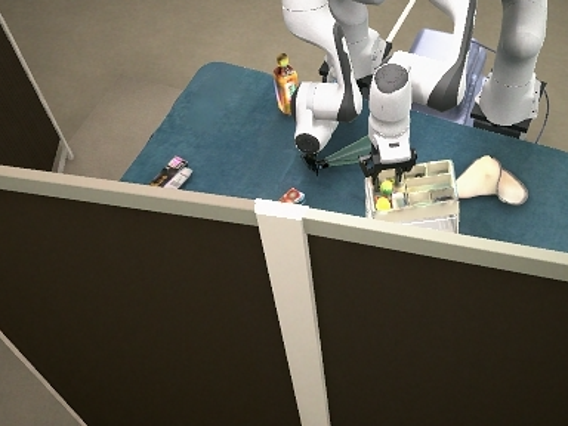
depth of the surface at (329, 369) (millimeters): 1049
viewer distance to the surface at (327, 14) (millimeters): 1726
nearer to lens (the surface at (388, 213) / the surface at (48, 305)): surface at (48, 305)
